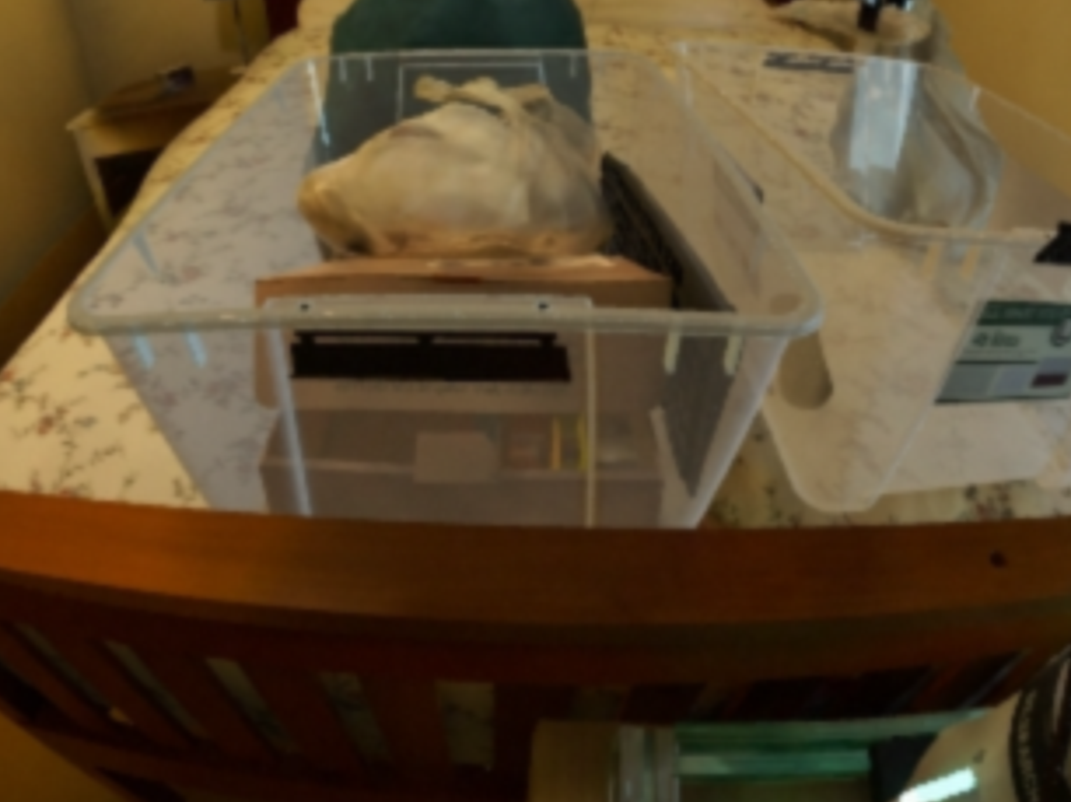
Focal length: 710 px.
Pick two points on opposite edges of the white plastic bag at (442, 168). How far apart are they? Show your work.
Real span ≈ 27.6 cm
Edge pixels: (315, 170), (598, 166)
Span in pixels = √((598 − 315)² + (170 − 166)²) = 283 px
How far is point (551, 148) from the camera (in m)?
0.616
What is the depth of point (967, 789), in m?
0.268
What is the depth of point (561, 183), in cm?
61.9
